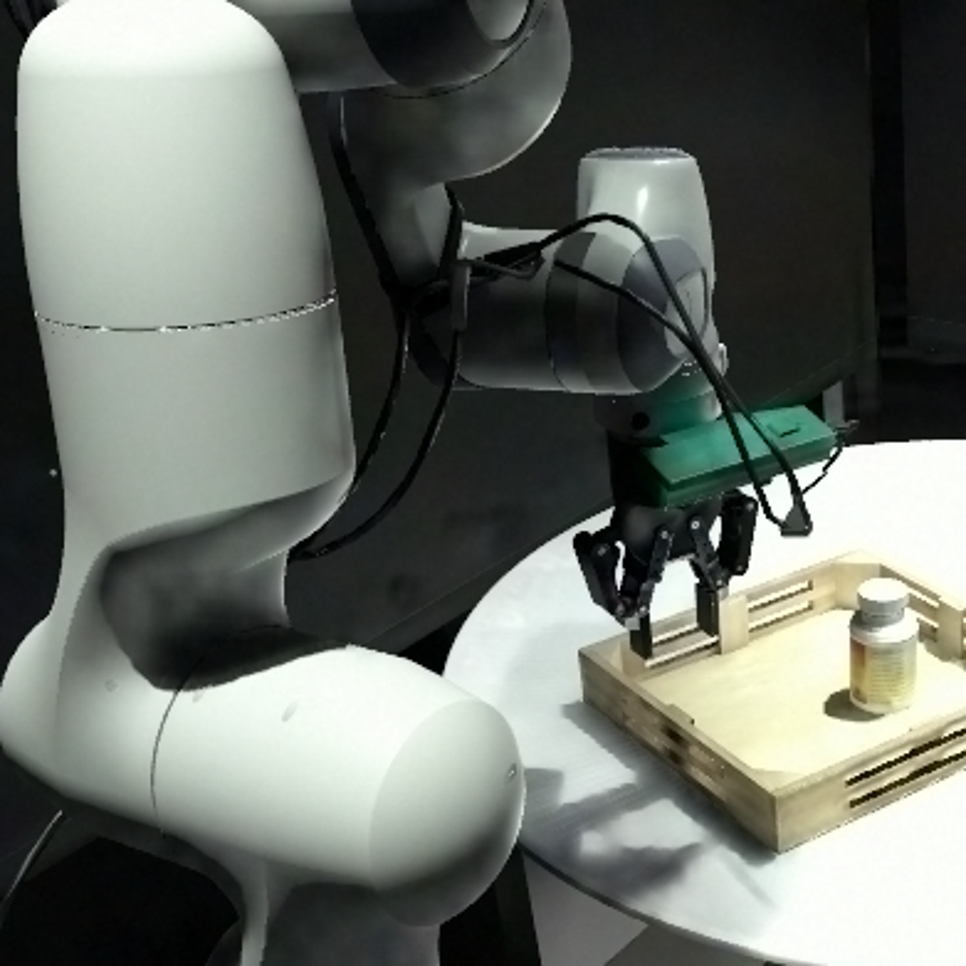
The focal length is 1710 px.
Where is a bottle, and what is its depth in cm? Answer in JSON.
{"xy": [883, 678], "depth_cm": 137.3}
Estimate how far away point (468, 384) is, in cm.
106.2
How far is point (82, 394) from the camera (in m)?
0.619
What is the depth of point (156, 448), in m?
0.619
